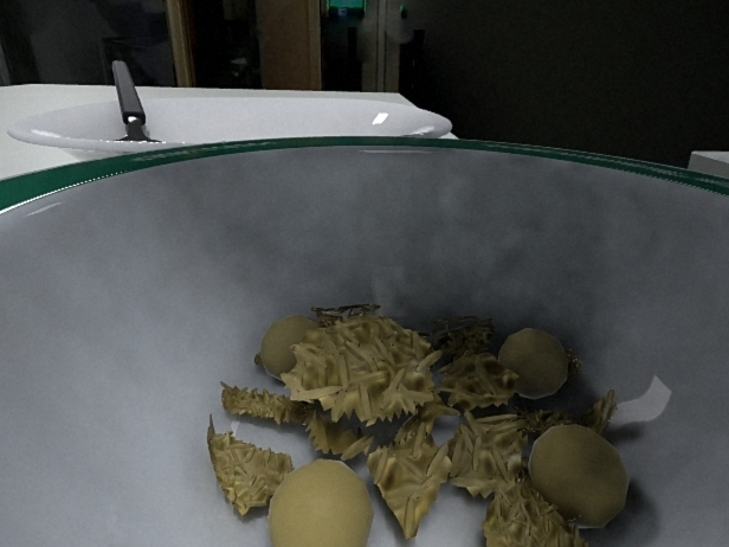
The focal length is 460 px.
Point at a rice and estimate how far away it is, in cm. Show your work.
Position in the image: (447, 343)
Edges: (434, 343), (494, 327)
Size in pixels = sqrt((494 - 434)**2 + (343 - 327)**2) = 62 px
True size ~ 1.5 cm
Distance = focal length * true size / size in pixels = 460 * 1.5 / 62 = 11.1 cm
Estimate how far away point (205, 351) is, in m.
0.096
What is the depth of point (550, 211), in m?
0.123
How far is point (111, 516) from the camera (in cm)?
5.6
